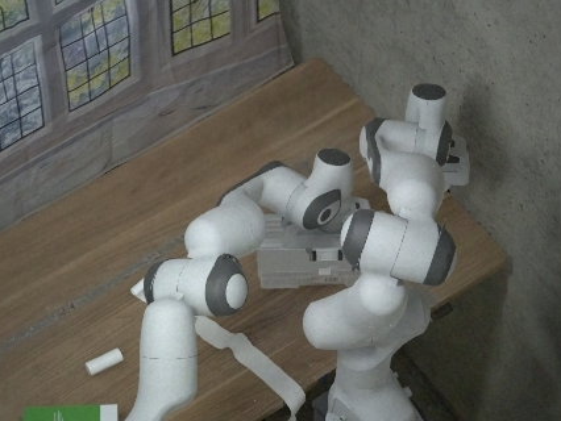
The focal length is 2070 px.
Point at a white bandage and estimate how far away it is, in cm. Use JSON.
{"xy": [266, 365], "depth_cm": 449.6}
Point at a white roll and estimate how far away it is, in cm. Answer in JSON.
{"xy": [94, 367], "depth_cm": 445.8}
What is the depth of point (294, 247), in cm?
444.3
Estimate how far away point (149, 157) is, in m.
4.816
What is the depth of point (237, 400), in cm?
444.6
